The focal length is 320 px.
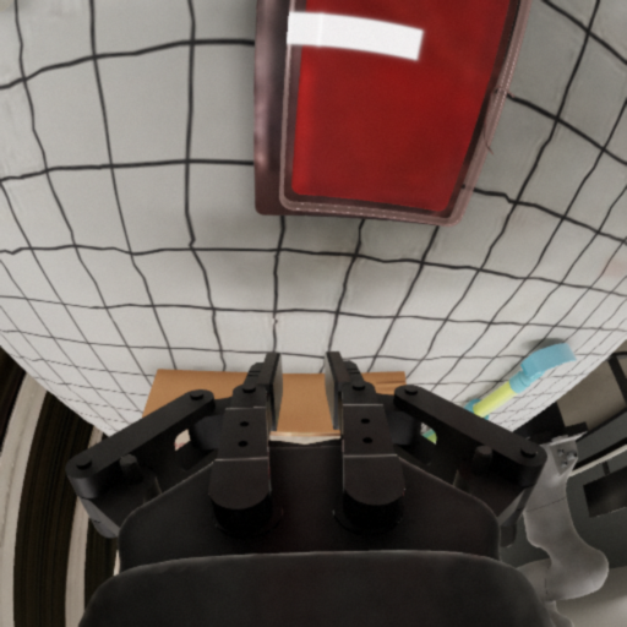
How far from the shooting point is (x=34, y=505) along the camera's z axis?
1.267 ft

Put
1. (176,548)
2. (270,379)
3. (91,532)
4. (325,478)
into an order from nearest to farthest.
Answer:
(176,548), (325,478), (270,379), (91,532)

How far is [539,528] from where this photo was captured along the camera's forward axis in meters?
0.46

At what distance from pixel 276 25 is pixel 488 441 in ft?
0.46

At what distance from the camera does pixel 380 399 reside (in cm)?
11.3

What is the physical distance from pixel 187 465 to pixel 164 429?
2.1cm

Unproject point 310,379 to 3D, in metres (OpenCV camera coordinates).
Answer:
(-0.002, 0.050, 0.244)

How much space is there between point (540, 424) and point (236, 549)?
770mm

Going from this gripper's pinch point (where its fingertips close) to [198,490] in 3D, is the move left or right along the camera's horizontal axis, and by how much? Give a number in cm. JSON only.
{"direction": "left", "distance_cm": 2.2}

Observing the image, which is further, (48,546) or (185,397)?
(48,546)

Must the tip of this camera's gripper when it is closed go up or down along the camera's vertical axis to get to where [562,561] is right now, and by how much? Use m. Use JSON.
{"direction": "down", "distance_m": 0.474}

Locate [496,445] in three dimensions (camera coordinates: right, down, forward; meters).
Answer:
(0.050, 0.036, 0.073)

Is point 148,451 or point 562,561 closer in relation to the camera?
point 148,451

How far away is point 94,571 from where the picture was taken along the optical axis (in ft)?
1.90

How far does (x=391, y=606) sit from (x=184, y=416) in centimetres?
8.8

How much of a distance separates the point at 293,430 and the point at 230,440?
0.494ft

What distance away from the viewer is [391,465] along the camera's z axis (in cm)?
6.1

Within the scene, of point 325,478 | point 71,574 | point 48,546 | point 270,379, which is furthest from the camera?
point 71,574

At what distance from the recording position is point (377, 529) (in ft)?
0.17

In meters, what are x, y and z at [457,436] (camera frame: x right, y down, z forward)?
(0.042, 0.036, 0.083)

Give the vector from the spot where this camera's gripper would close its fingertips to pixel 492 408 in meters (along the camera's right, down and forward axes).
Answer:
(0.187, 0.066, 0.131)

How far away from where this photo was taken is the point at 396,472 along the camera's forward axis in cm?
5.9

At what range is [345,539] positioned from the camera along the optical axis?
0.05m

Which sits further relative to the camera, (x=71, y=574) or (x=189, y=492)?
(x=71, y=574)

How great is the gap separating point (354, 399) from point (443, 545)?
61mm

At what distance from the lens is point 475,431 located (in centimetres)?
8.1

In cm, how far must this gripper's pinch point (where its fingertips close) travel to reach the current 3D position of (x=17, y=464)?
58.6
